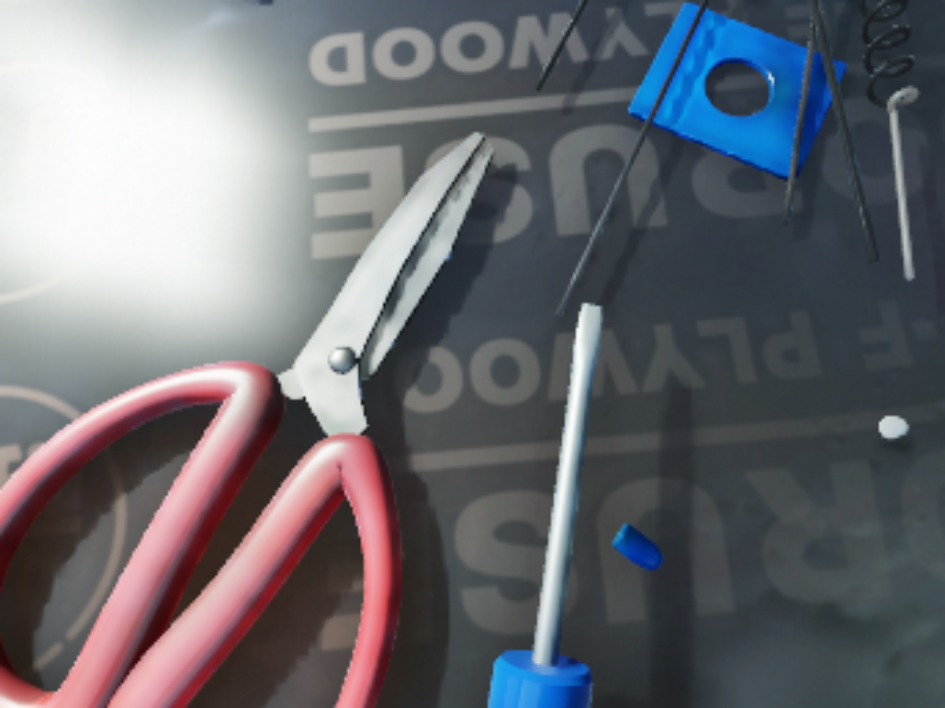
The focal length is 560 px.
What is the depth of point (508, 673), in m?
0.085
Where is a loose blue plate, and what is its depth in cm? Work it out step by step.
Location: (778, 56)
Opposite edges: (679, 66), (798, 115)
Size in the image = sqrt((798 - 679)**2 + (115 - 66)**2) = 129 px
Physical size ~ 3.0 cm
Depth = focal length * physical size / size in the image = 560 * 3.0 / 129 = 13.0 cm
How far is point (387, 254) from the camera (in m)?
0.118
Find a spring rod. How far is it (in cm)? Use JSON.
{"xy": [855, 172], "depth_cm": 8.7}
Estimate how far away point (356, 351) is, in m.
0.113
